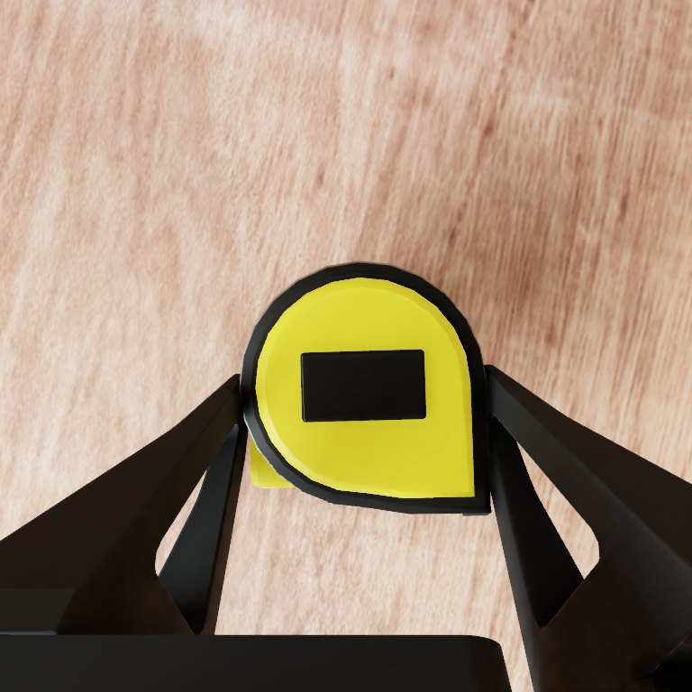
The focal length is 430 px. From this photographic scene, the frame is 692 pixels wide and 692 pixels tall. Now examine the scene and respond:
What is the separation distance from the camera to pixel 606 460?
0.074 meters

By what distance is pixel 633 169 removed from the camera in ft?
0.546

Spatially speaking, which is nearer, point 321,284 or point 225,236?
point 321,284

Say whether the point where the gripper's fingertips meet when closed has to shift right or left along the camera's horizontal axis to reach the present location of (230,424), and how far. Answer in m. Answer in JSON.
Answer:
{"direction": "left", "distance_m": 0.034}

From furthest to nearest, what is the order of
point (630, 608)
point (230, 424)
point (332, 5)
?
point (332, 5), point (230, 424), point (630, 608)

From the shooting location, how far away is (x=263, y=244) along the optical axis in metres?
0.167

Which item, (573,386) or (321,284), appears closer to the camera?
(321,284)

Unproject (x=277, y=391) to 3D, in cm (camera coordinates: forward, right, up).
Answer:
(11.0, -1.8, -1.2)

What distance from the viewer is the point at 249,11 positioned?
6.55 inches

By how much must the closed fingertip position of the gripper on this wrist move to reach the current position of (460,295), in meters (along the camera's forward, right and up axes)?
(0.039, 0.040, 0.031)

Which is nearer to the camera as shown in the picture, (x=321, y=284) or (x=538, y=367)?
(x=321, y=284)

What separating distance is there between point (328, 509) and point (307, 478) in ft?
0.200

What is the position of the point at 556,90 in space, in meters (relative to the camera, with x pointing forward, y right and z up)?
(0.166, 0.082, 0.100)

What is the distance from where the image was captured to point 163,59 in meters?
0.166

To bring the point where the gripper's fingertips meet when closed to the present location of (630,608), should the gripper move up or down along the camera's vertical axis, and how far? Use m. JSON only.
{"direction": "down", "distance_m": 0.027}

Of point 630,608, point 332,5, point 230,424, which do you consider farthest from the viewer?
point 332,5

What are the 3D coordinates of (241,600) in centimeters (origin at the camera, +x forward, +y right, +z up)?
(16.7, -4.1, -10.0)

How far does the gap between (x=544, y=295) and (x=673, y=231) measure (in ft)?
0.184

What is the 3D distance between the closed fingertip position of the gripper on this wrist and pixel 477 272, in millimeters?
73

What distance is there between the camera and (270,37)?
0.546ft

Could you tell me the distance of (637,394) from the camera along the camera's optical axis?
0.167 meters

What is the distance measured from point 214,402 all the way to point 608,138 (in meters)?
0.176

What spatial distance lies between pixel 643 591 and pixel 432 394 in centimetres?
5.8

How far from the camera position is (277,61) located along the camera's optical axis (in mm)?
166

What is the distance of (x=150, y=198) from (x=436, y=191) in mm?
112

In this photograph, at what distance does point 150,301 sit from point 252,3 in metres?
0.123

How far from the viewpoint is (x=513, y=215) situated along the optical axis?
6.56 inches
